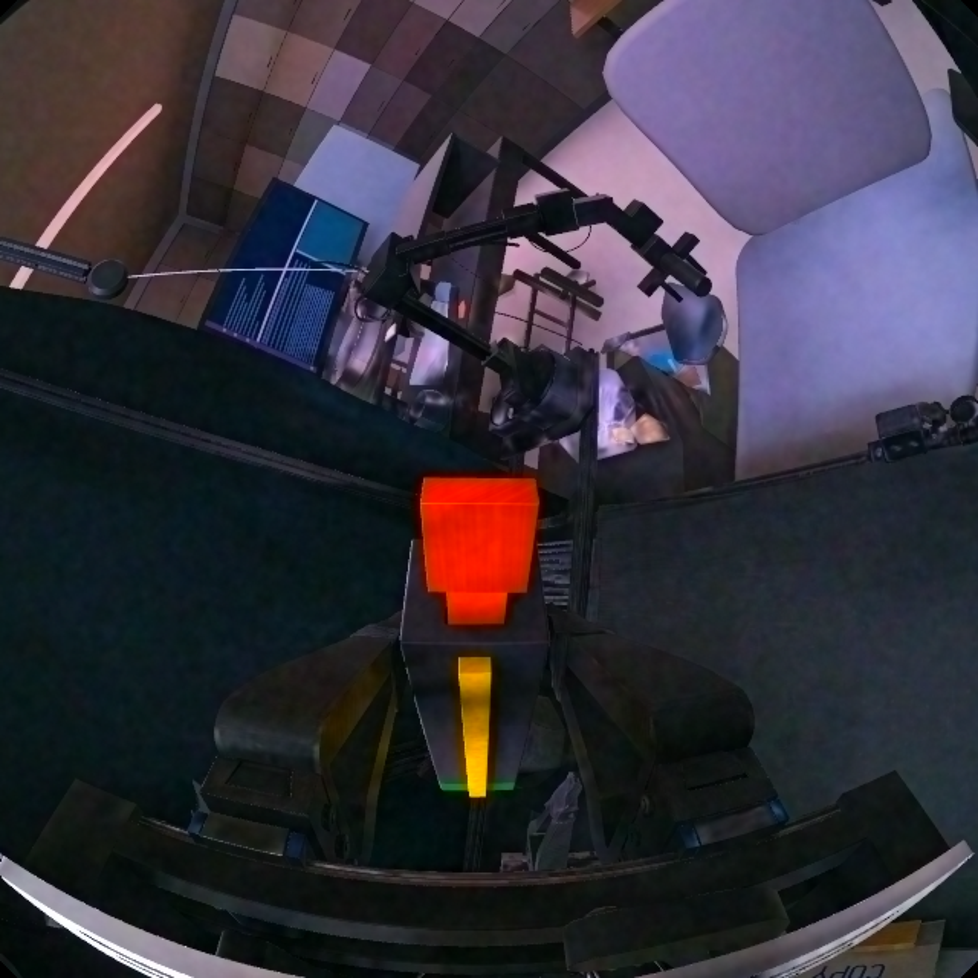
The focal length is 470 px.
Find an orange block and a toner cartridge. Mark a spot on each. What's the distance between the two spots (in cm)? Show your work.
Orange block: at (489, 564), depth ≈ 9.6 cm
Toner cartridge: at (469, 728), depth ≈ 13.0 cm
Difference across the image ≈ 5.8 cm
Depth difference = 13.0 − 9.6 = 3.4 cm
Total distance = √(difference across the image² + depth difference²) = √(5.8² + 3.4²) = 6.7 cm
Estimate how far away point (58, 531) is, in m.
0.405
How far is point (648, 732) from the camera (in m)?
0.068
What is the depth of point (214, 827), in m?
0.048
